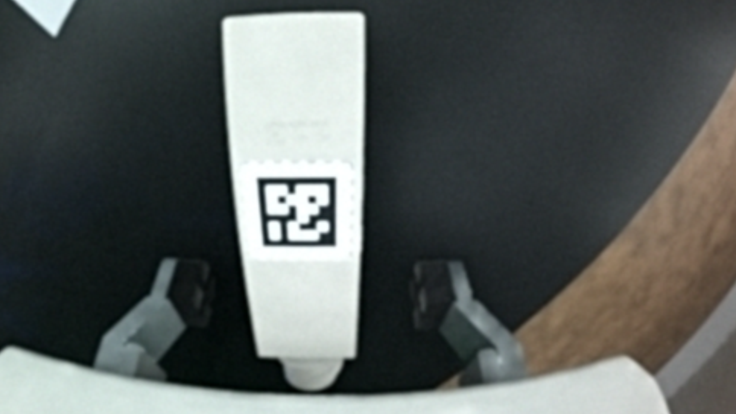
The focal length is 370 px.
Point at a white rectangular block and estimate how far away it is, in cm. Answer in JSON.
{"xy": [303, 203], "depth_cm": 9.0}
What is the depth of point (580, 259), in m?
0.136
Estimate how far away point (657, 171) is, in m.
0.121
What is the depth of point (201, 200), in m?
0.125
